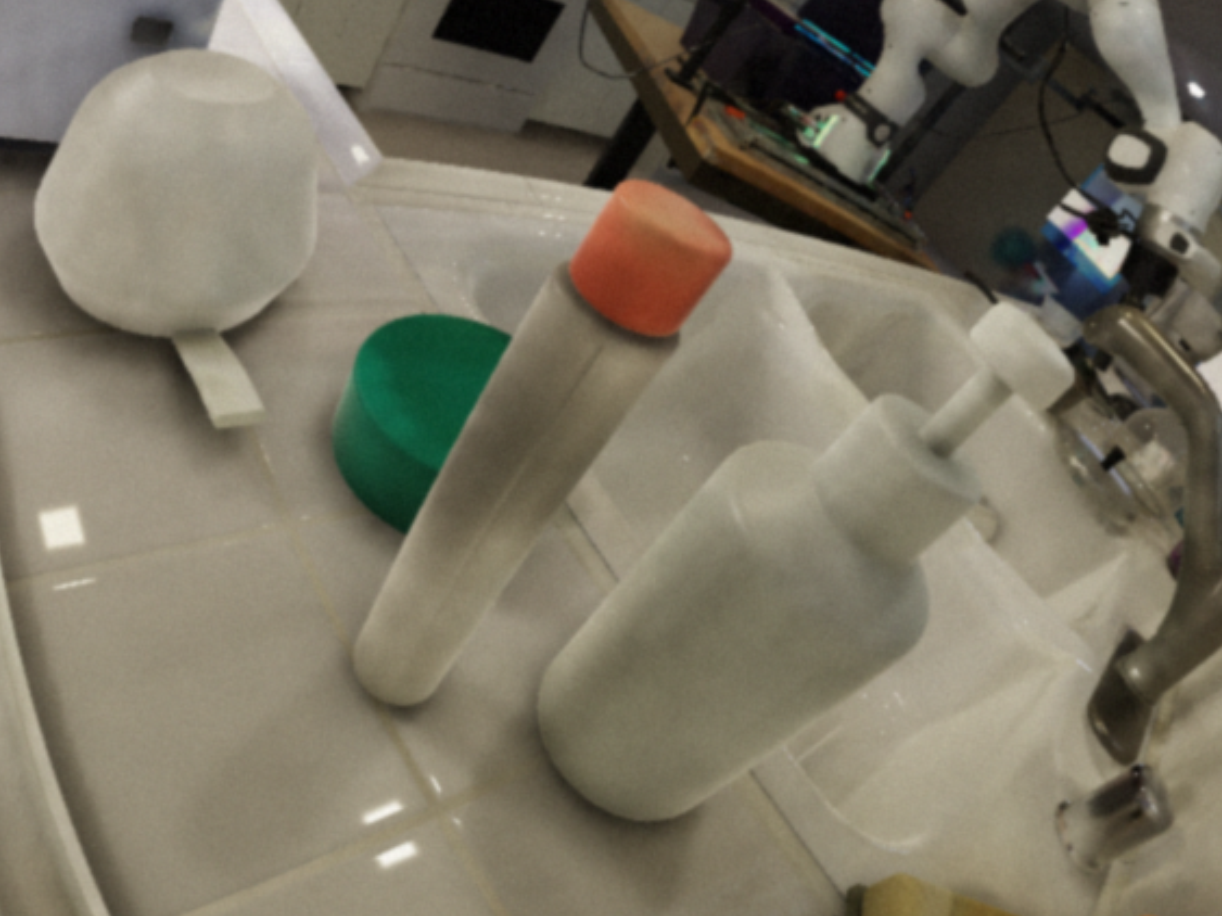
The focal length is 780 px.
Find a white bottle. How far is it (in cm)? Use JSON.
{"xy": [810, 587], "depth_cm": 18.3}
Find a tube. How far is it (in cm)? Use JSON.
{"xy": [650, 278], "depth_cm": 13.5}
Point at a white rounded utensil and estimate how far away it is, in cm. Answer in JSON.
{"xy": [198, 207], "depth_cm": 22.5}
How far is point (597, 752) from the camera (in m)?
0.235
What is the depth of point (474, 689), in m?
0.254
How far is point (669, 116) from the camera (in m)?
1.339
